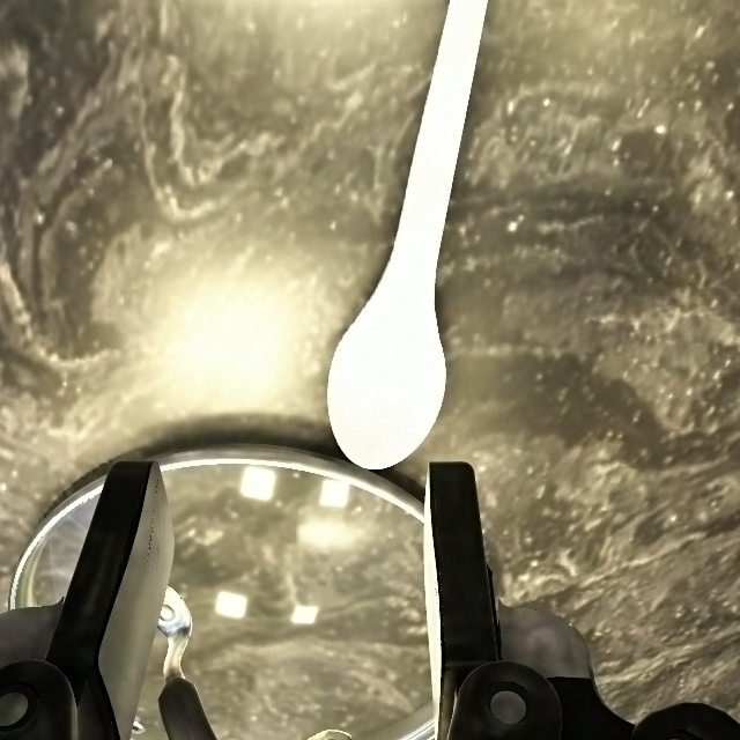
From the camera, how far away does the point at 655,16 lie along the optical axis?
0.21m

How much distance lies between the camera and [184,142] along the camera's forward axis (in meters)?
0.22

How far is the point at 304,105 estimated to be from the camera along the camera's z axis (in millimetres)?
219

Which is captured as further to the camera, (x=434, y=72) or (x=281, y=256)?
(x=281, y=256)

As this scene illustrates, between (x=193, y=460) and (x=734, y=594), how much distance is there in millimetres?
195

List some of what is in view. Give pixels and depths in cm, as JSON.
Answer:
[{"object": "white spoon", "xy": [406, 367], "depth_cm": 25.8}]

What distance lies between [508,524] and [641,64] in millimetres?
150

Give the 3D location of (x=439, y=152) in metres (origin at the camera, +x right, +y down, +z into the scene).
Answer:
(0.017, -0.054, 0.219)

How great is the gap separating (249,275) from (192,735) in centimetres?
13.3

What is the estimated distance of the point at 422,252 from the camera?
9.15 inches

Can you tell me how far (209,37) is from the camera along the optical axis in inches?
8.29

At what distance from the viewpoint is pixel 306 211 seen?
23.4 cm

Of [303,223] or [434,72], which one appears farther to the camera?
[303,223]

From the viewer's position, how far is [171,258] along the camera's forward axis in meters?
0.24

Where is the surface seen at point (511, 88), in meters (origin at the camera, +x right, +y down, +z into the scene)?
(0.035, -0.069, 0.217)

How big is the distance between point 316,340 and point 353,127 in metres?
0.06

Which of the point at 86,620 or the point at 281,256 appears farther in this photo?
the point at 281,256

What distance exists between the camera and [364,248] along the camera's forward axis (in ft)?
0.79
